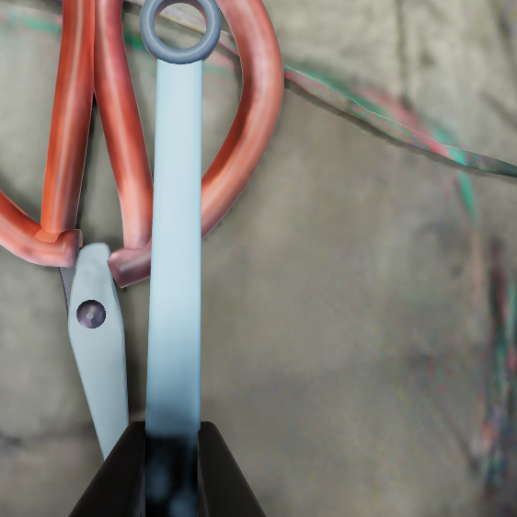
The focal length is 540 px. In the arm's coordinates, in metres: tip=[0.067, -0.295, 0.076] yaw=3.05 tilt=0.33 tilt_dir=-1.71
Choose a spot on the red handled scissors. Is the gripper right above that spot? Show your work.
Red handled scissors: pixel (96, 269)
Going straight down, the gripper lands at: (172, 330)
Offset right in the picture: about -0.024 m
Offset up in the picture: about 0.023 m
Picture right, in the arm's axes = (cos(yaw), sin(yaw)) = (cos(3.05), sin(3.05)) = (-0.996, 0.091)
Picture up, in the arm's axes = (-sin(yaw), cos(yaw)) = (-0.091, -0.996)
Move = offset right * picture right + offset up * picture up = -0.024 * (-0.996, 0.091) + 0.023 * (-0.091, -0.996) = (0.022, -0.025) m
Goal = tip + move = (0.067, -0.295) + (0.022, -0.025) = (0.089, -0.320) m
Distance to move = sqrt(0.022^2 + (-0.025)^2) = 0.033 m
Lined up (within 0.02 m)? 0.033 >= 0.02, so no
